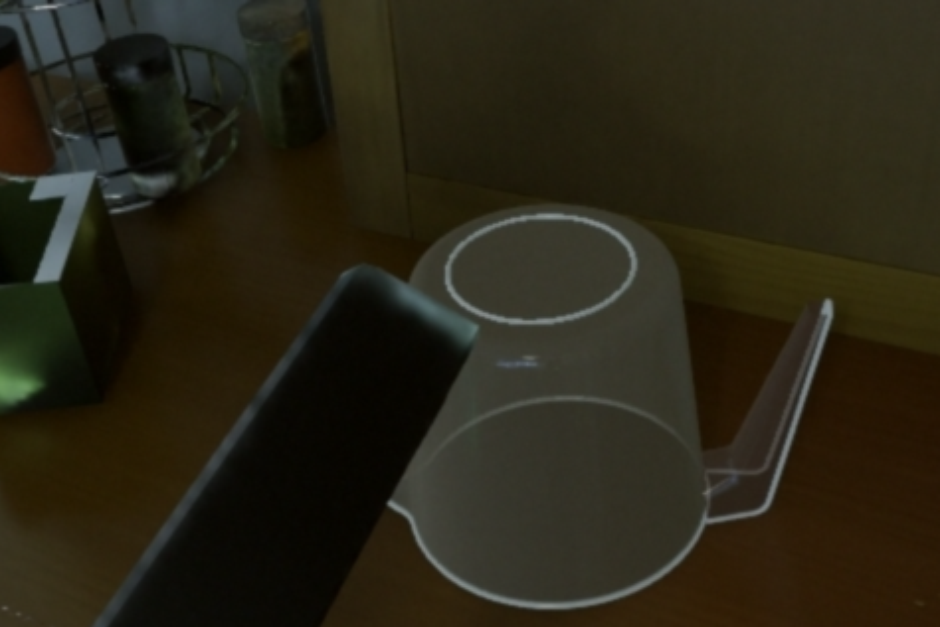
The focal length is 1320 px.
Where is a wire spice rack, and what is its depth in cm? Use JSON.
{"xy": [117, 179], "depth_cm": 83.1}
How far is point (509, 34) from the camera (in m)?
0.651
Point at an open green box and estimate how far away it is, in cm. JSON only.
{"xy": [40, 277], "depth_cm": 61.8}
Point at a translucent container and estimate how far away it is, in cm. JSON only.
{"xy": [503, 481], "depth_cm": 50.2}
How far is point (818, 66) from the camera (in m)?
0.584
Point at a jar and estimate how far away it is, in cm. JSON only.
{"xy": [280, 80], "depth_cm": 82.0}
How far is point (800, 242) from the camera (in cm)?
63.5
